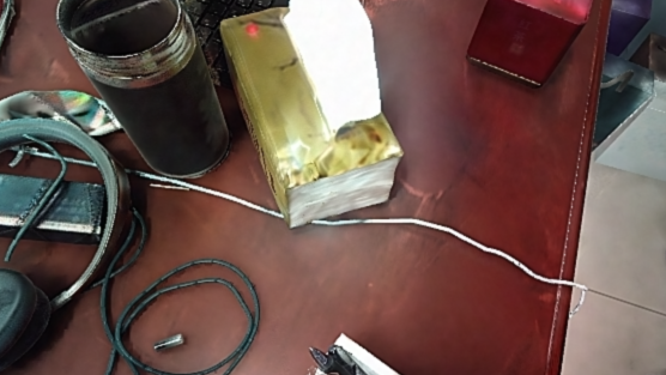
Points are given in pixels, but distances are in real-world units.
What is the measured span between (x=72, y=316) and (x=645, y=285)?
4.277ft

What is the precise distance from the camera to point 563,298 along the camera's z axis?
38.3cm

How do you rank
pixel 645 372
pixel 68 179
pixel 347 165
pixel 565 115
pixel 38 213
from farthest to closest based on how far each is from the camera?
pixel 645 372
pixel 565 115
pixel 68 179
pixel 38 213
pixel 347 165

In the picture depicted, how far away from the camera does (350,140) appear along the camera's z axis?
35.1 cm

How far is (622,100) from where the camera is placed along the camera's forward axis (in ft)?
3.517

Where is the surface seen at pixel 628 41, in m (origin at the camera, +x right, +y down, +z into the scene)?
(0.774, -0.376, 1.117)

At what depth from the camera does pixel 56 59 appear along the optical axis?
0.494 meters

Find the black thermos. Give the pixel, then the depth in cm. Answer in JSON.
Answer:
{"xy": [162, 86], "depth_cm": 33.3}

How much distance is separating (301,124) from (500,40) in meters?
0.252

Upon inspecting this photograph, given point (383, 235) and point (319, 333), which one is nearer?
point (319, 333)

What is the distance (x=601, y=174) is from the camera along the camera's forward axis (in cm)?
126.1

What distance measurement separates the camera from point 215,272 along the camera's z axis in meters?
0.392

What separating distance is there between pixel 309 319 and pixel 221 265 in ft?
0.301

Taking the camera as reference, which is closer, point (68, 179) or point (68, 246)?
point (68, 246)

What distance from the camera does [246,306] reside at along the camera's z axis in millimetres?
375

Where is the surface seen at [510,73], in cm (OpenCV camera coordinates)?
(20.3, -12.6, 49.4)

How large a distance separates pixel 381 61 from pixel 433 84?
0.063 m

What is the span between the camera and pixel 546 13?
422 mm
